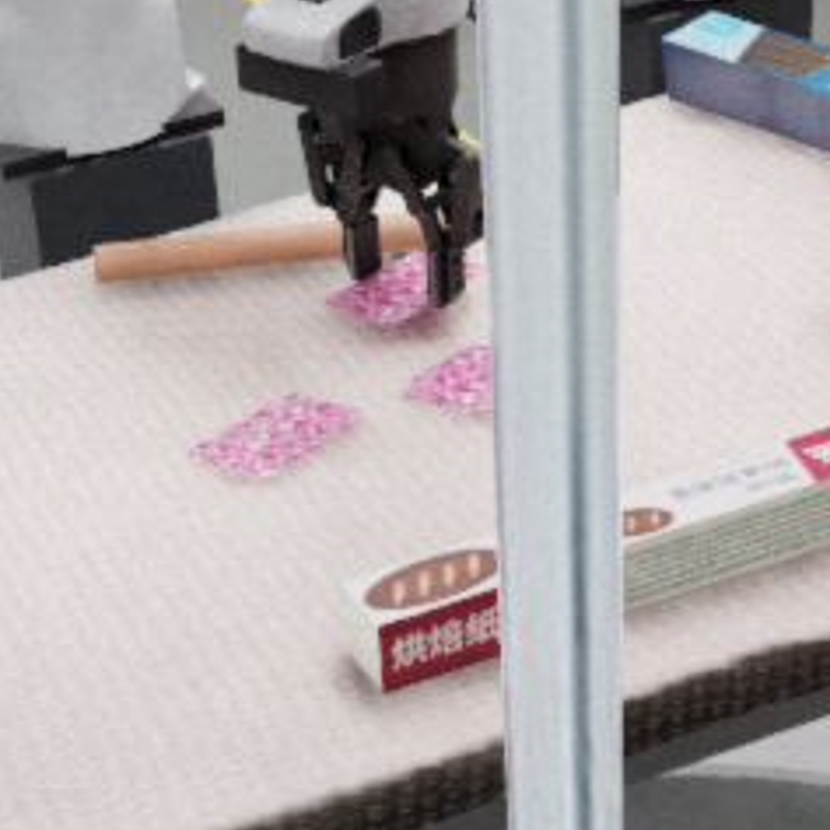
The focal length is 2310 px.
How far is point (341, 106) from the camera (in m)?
1.243
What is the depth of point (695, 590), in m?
1.108
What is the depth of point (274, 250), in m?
1.454
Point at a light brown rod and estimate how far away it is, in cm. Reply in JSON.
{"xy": [204, 253], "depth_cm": 145.8}
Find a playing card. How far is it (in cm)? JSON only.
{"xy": [407, 281], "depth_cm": 139.4}
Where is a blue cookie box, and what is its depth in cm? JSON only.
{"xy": [814, 92], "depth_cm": 148.8}
